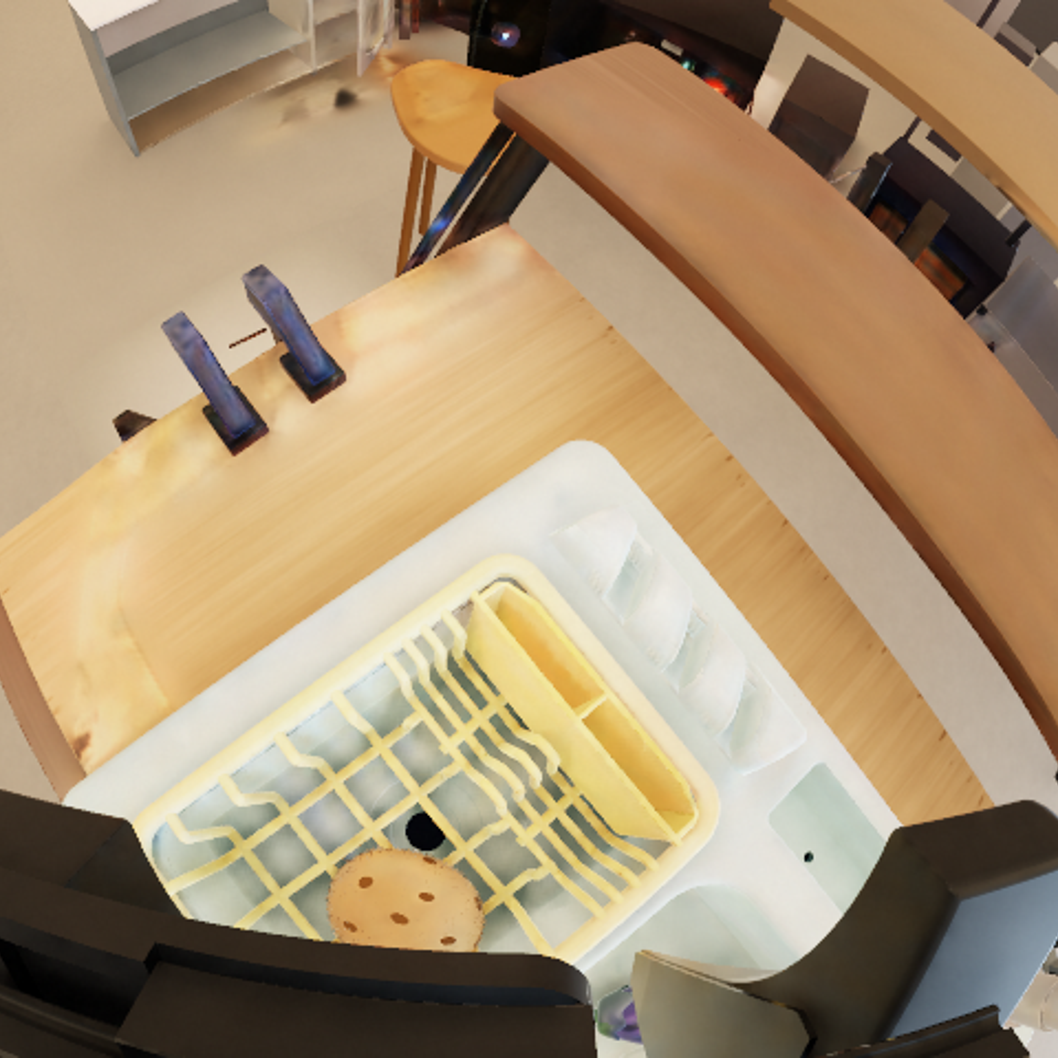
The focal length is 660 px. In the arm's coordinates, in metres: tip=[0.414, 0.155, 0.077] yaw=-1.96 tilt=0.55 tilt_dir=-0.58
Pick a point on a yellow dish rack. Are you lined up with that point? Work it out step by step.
Yellow dish rack: pixel (523, 657)
Spot straight below the gripper: (475, 876)
Offset right in the image ≈ 0.011 m
Offset up in the image ≈ 0.087 m
Image right, in the arm's axes = (cos(yaw), sin(yaw)) = (cos(-1.96), sin(-1.96)) = (-0.379, -0.925)
Image up, in the arm's axes = (-sin(yaw), cos(yaw)) = (0.925, -0.379)
Move = offset right · image right + offset up · image up = 0.011 · (-0.379, -0.925) + 0.087 · (0.925, -0.379) = (0.076, -0.043) m
New position = tip + move = (0.414, 0.155) + (0.076, -0.043) = (0.490, 0.112) m
Distance to move = √(0.076² + (-0.043)²) = 0.087 m
Lined up (within 0.02 m)? 0.087 ≥ 0.02, so no
